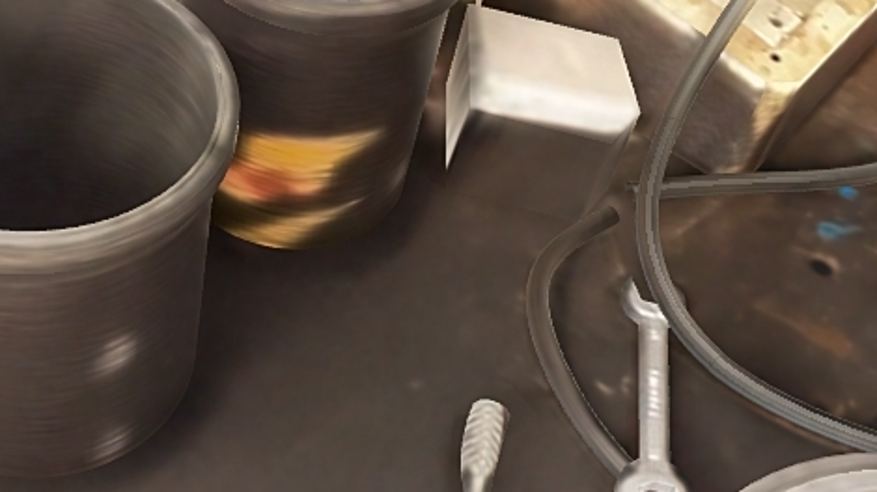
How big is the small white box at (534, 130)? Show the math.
Actual size ~ 7.3 cm
Opposite edges: (516, 206), (560, 26)
Size in pixels = sqrt((560 - 516)**2 + (206 - 26)**2) = 185 px
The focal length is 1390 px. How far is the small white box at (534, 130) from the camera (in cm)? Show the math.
Distance from the camera = focal length * actual size / size in pixels = 1390 * 7.3 / 185 = 54.8 cm
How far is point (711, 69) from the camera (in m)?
0.54
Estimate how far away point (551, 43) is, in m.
0.54
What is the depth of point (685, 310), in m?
0.50
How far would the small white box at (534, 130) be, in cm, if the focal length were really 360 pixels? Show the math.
Distance from the camera = focal length * actual size / size in pixels = 360 * 7.3 / 185 = 14.2 cm
